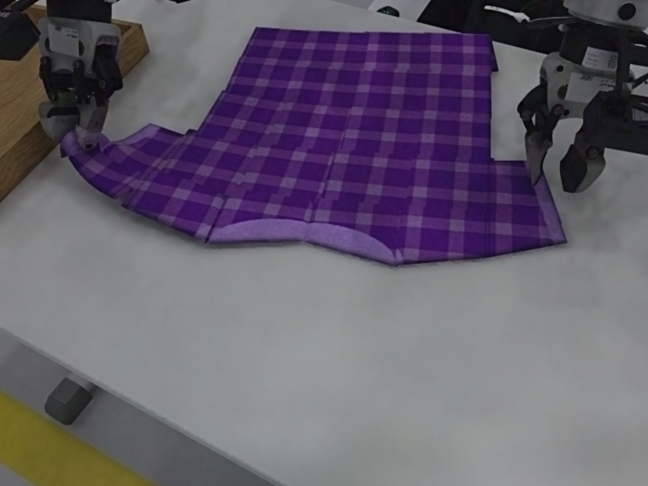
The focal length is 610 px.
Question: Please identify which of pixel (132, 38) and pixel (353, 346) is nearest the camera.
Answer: pixel (353, 346)

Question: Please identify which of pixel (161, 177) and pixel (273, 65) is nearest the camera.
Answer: pixel (161, 177)

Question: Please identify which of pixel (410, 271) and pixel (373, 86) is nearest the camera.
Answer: pixel (410, 271)

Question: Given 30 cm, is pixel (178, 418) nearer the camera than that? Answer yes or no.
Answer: no

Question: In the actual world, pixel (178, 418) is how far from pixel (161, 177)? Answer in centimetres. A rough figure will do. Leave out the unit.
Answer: 26

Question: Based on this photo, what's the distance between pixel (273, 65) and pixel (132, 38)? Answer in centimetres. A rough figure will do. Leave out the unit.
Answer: 18

